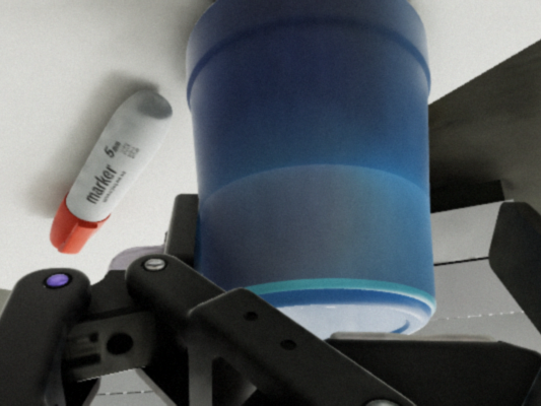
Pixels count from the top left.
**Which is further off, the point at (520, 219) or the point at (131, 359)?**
The point at (520, 219).

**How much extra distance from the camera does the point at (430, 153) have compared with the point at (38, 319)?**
About 1.343 m.

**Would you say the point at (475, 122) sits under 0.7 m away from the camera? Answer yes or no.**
No.

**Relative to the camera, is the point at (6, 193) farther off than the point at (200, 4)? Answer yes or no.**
Yes.

